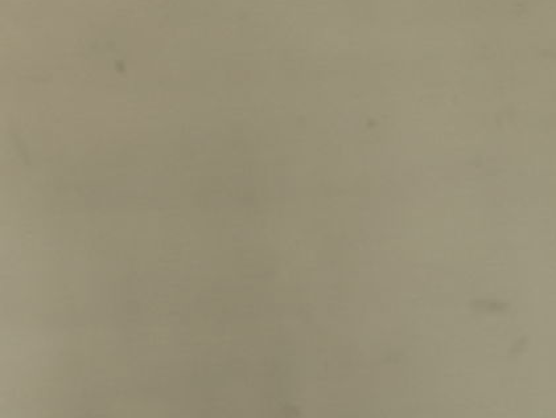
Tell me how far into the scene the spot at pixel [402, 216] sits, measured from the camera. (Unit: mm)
313 mm
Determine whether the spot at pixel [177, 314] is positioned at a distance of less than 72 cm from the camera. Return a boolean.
True
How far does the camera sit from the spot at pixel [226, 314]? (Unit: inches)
12.3 in
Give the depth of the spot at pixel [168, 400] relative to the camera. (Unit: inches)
12.1 in
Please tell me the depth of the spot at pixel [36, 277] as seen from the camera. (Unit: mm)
320 mm
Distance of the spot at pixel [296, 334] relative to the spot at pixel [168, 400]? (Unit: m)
0.043 m
